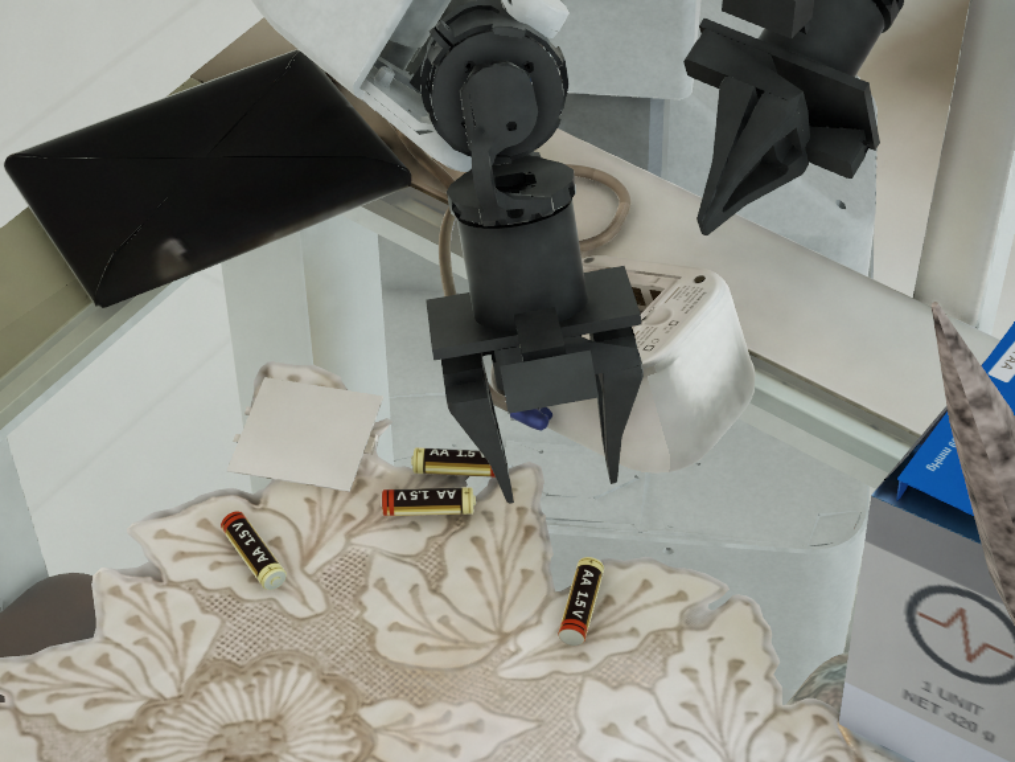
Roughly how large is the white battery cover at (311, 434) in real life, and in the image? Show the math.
True size ≈ 7.4 cm
Edge pixels: (245, 424), (376, 445)
Size in pixels = sqrt((376 - 245)^2 + (445 - 424)^2) = 133 px
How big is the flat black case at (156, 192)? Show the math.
True size ≈ 20.7 cm
Edge pixels: (47, 235), (359, 114)
Size in pixels = sqrt((359 - 47)^2 + (235 - 114)^2) = 335 px
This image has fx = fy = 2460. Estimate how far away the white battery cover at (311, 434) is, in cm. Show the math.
Depth = focal length * true size / size in pixels = 2460 * 7.4 / 133 = 136.9 cm
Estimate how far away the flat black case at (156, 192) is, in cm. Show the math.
Depth = focal length * true size / size in pixels = 2460 * 20.7 / 335 = 152.0 cm
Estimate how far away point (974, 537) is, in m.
1.082
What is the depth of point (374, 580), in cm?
128.8
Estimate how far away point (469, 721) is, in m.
1.224
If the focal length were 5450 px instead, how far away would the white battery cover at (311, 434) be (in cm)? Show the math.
Depth = focal length * true size / size in pixels = 5450 * 7.4 / 133 = 303.2 cm
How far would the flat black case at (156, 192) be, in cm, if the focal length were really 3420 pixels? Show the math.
Depth = focal length * true size / size in pixels = 3420 * 20.7 / 335 = 211.3 cm
